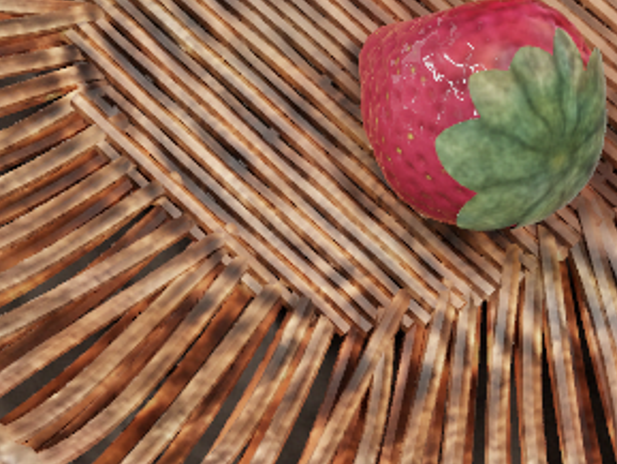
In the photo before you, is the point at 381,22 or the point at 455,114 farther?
the point at 381,22

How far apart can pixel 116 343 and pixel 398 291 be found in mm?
40

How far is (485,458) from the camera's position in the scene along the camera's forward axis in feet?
1.106

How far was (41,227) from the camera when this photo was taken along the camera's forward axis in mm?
360

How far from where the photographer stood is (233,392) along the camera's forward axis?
1.183 feet

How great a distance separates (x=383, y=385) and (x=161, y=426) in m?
0.031

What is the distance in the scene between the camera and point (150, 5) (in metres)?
0.369

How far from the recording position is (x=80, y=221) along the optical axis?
0.362 metres

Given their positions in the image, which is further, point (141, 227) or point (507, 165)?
point (141, 227)

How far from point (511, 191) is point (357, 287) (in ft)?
0.109

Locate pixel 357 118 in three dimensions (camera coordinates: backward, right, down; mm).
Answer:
(-361, 7, -16)

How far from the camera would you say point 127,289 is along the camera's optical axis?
35.4 cm

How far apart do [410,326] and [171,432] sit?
0.037 metres

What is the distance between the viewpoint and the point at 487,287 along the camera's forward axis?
350 millimetres

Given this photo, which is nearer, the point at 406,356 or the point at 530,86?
the point at 530,86

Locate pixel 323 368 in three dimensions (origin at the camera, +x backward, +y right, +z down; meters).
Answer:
(-0.359, 0.002, 0.020)

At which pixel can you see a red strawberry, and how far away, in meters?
(457,142), 0.328 meters

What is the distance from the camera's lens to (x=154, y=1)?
14.57 inches
